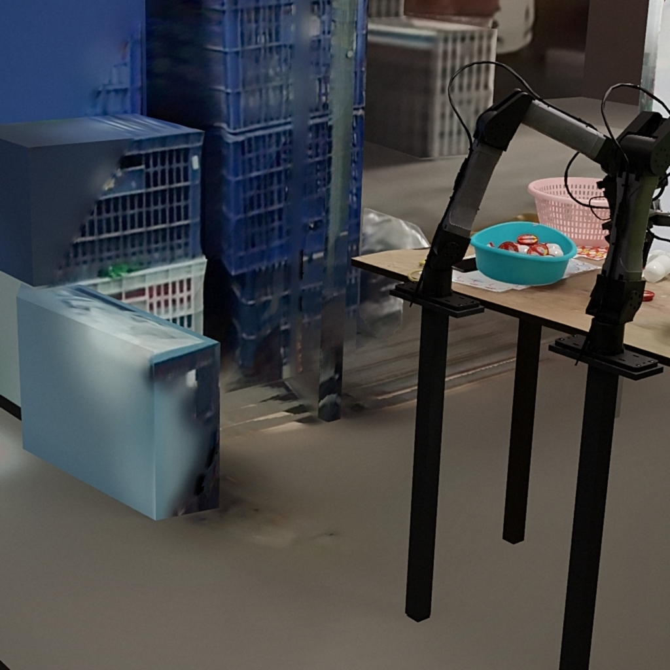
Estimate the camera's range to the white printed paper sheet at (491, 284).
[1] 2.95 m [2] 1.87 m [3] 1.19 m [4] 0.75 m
1
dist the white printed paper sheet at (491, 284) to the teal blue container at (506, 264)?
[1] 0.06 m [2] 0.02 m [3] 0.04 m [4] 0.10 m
1
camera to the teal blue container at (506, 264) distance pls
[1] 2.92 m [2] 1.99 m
1
